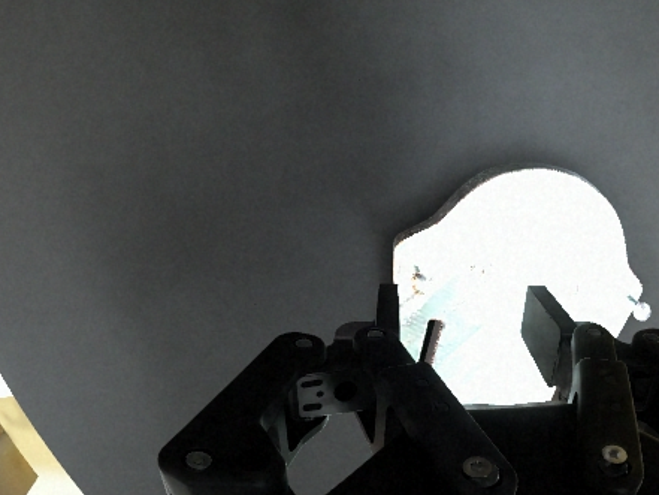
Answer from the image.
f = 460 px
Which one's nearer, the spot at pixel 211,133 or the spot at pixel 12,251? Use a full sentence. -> Of the spot at pixel 211,133 and the spot at pixel 12,251, the camera is closer to the spot at pixel 211,133.
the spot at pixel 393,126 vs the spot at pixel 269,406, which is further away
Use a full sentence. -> From the camera's viewpoint, the farther of the spot at pixel 393,126 and the spot at pixel 269,406 is the spot at pixel 393,126.
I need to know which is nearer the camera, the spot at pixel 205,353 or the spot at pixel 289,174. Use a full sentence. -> Between the spot at pixel 205,353 and the spot at pixel 289,174, the one more in the foreground is the spot at pixel 289,174.
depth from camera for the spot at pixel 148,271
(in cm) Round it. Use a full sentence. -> The spot at pixel 148,271 has a depth from the camera of 33 centimetres.
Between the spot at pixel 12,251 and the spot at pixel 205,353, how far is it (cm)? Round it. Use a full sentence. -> From the spot at pixel 205,353 to the spot at pixel 12,251 it is 19 centimetres.
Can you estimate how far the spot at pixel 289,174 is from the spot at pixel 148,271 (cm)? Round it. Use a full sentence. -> distance from the spot at pixel 148,271 to the spot at pixel 289,174 is roughly 13 centimetres
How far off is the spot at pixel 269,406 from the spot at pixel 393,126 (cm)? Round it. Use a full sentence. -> Measured point to point, the spot at pixel 393,126 and the spot at pixel 269,406 are 22 centimetres apart.
